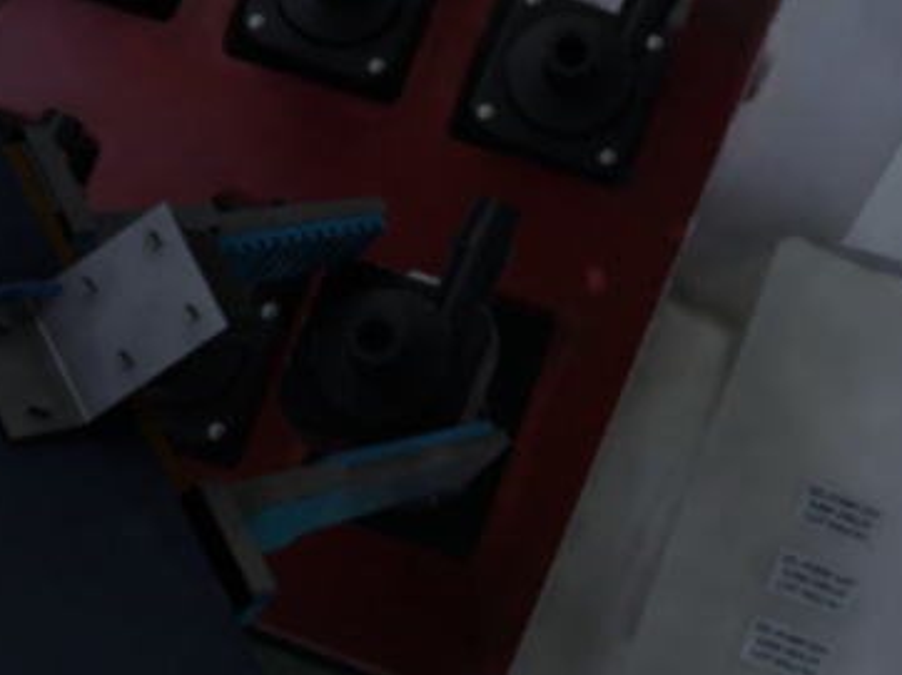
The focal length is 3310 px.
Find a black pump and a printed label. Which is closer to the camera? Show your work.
Black pump: pixel (601, 93), depth ≈ 78.5 cm
Printed label: pixel (806, 576), depth ≈ 88.6 cm
Comparison: 78.5 < 88.6
Closer to the camera: black pump
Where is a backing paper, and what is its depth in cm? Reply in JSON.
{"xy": [840, 364], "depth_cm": 90.4}
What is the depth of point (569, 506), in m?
0.766
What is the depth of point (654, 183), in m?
0.790
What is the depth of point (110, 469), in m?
0.611
